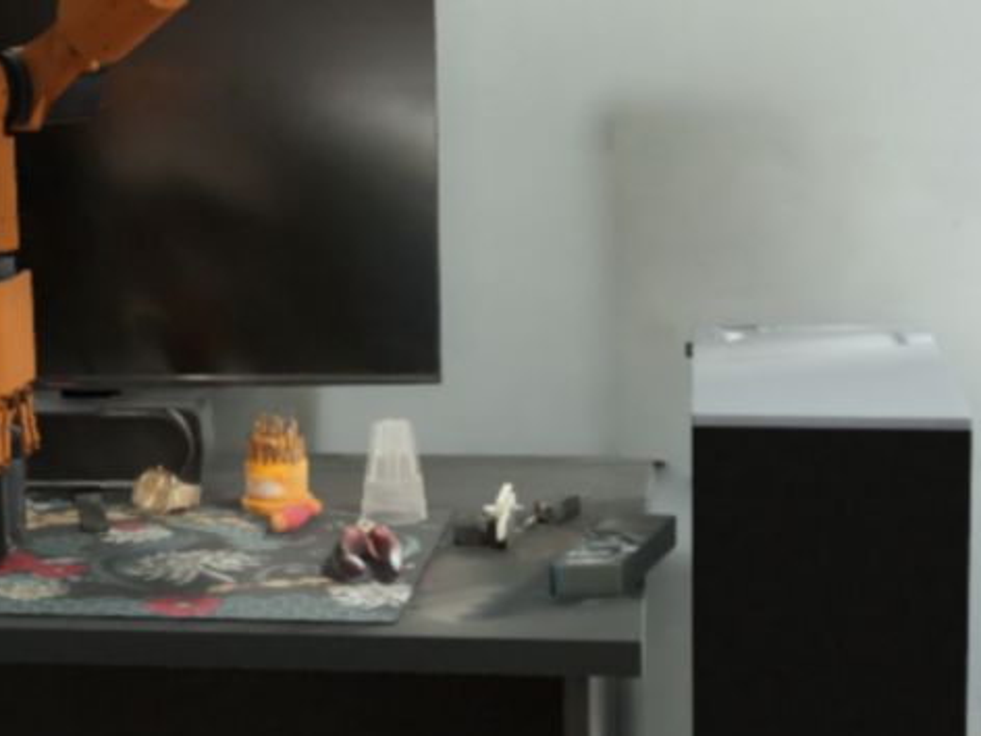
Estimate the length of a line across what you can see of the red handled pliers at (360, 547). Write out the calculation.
Real size: about 5.1 cm
Opposite edges: (332, 547), (401, 547)
Apparent size = 401 - 332 = 69 px
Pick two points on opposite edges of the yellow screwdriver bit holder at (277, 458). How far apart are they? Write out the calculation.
Real size: about 4.8 cm
Opposite edges: (245, 464), (305, 457)
Apparent size = sqrt((305 - 245)^2 + (464 - 457)^2) = 60 px
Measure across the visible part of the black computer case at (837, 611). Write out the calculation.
Real size: about 18.4 cm
Opposite edges: (692, 611), (968, 611)
Apparent size = 968 - 692 = 276 px
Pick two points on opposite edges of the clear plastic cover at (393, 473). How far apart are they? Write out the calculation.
Real size: about 8.0 cm
Opposite edges: (393, 419), (393, 523)
Apparent size = 523 - 419 = 104 px
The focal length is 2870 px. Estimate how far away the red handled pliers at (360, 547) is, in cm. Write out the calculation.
Depth = focal length * real size / apparent size = 2870 * 5.1 / 69 = 212.1 cm
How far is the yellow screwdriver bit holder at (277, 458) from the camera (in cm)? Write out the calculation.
Depth = focal length * real size / apparent size = 2870 * 4.8 / 60 = 229.6 cm
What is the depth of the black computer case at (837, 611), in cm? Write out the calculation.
Depth = focal length * real size / apparent size = 2870 * 18.4 / 276 = 191.3 cm
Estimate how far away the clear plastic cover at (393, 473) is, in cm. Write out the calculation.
Depth = focal length * real size / apparent size = 2870 * 8.0 / 104 = 220.8 cm
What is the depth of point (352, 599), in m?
2.001
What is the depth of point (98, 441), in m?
2.363
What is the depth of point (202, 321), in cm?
237.3
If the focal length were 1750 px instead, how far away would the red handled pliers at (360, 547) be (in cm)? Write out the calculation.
Depth = focal length * real size / apparent size = 1750 * 5.1 / 69 = 129.3 cm
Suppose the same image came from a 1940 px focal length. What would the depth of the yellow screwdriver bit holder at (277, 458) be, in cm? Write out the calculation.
Depth = focal length * real size / apparent size = 1940 * 4.8 / 60 = 155.2 cm
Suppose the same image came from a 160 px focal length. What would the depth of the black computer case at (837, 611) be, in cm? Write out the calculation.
Depth = focal length * real size / apparent size = 160 * 18.4 / 276 = 10.7 cm
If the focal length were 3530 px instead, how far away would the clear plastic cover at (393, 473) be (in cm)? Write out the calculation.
Depth = focal length * real size / apparent size = 3530 * 8.0 / 104 = 271.5 cm
